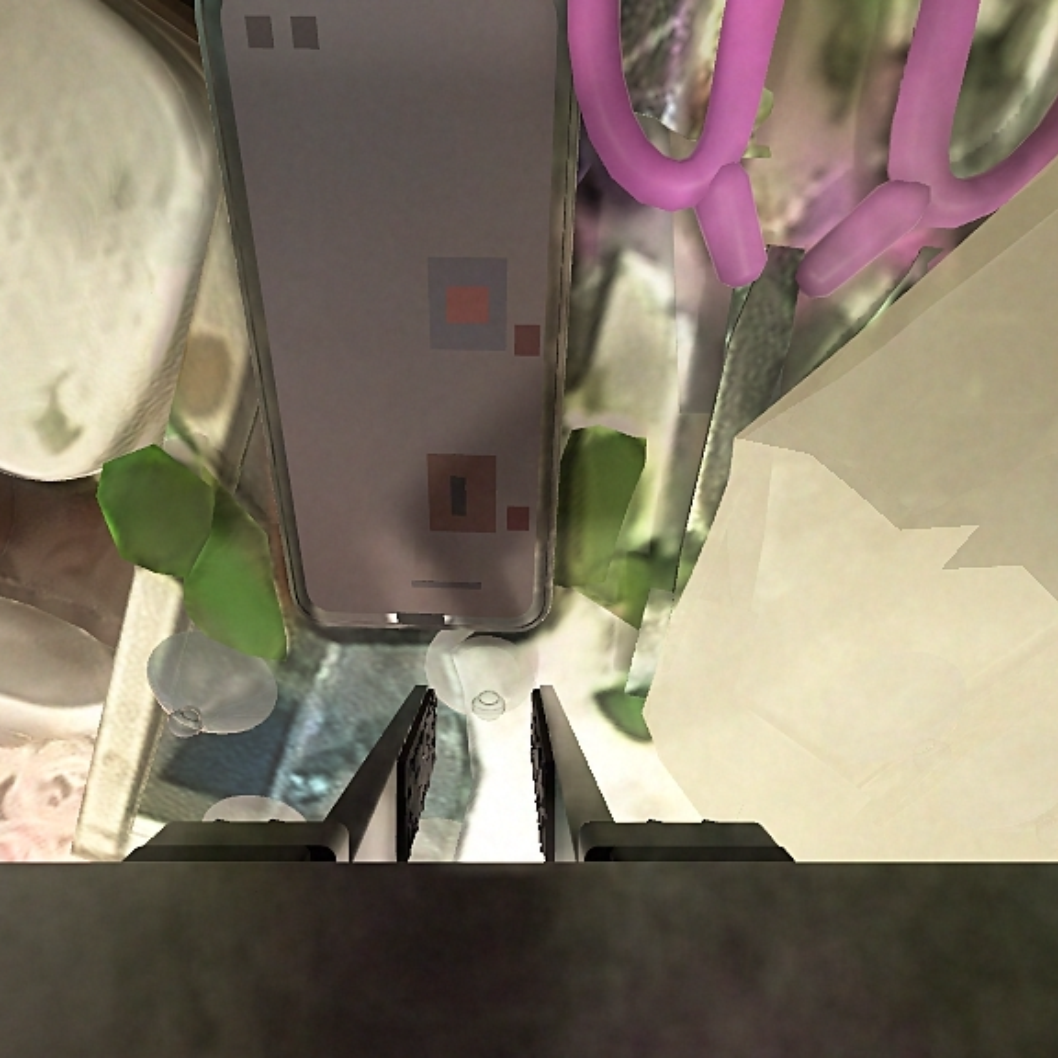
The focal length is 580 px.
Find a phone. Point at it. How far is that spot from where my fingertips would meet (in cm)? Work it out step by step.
Where the fingertips would meet: pixel (483, 727), depth ~ 17.2 cm
Phone: pixel (439, 515), depth ~ 15.6 cm
Ahead = object depth - fingertip depth = 15.6 - 17.2 = -1.6 cm
Right of the fingertips ~ -1.1 cm
Down from the fingertips ~ -6.2 cm
Straight-line distance = sqrt(ahead**2 + right**2 + down**2) = sqrt((-1.6)**2 + (-1.1)**2 + (-6.2)**2) = 6.5 cm
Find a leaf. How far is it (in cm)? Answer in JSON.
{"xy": [164, 496], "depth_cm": 15.6}
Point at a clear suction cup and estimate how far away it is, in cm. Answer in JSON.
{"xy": [489, 675], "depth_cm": 17.7}
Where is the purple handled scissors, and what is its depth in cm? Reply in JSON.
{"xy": [752, 41], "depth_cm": 10.6}
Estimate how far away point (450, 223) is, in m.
0.126
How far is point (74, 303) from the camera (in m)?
0.324
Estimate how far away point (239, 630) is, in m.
0.180
